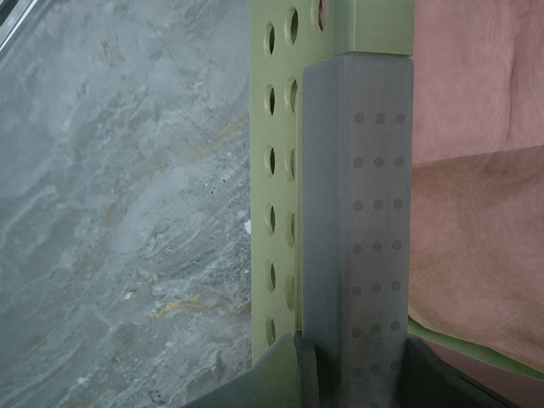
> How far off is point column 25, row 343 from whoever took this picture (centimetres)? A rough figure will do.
26
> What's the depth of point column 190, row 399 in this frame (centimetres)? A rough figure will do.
30
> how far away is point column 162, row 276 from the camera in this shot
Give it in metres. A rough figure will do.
0.28
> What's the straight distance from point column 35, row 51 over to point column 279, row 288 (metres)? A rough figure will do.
0.19
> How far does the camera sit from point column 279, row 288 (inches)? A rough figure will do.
5
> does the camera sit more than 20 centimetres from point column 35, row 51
Yes
